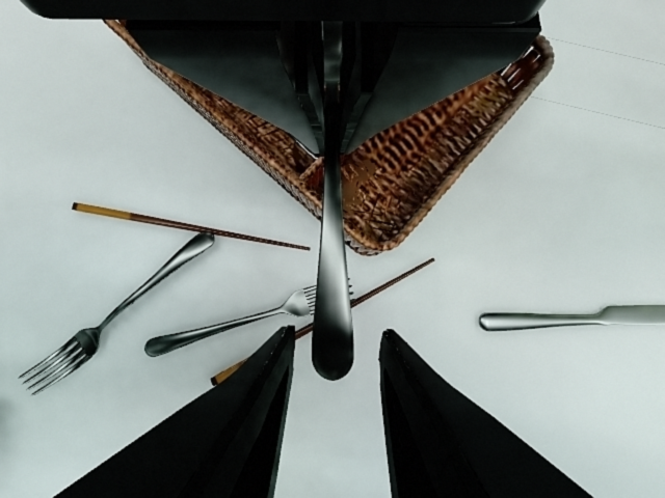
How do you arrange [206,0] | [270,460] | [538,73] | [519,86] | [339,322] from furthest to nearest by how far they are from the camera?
[519,86] → [538,73] → [339,322] → [270,460] → [206,0]

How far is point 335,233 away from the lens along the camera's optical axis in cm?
9.2

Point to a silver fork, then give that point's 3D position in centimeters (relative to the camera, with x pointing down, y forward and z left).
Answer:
[88, 341], at (8.3, 21.4, 21.9)

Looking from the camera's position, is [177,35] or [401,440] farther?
[401,440]

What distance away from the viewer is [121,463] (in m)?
0.04

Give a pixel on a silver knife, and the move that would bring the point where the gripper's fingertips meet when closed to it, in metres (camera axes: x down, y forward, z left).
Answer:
(618, 316), offset (0.026, 0.124, -0.261)

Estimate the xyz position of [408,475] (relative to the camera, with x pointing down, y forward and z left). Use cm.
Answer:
(6.3, 6.6, -2.1)

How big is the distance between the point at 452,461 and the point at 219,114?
0.24 metres

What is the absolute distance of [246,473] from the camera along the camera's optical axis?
0.07 metres

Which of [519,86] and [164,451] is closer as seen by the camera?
[164,451]

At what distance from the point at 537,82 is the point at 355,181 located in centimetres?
16.6

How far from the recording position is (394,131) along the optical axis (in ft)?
0.79

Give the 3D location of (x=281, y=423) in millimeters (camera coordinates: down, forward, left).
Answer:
(55, 75, 16)

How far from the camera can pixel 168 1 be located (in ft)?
0.10

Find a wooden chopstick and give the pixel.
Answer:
(167, 222)

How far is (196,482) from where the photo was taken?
0.112ft

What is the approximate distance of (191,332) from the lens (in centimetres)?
21.1

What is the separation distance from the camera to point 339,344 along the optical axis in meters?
0.09

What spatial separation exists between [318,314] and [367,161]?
18.6cm

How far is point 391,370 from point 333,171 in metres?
0.07
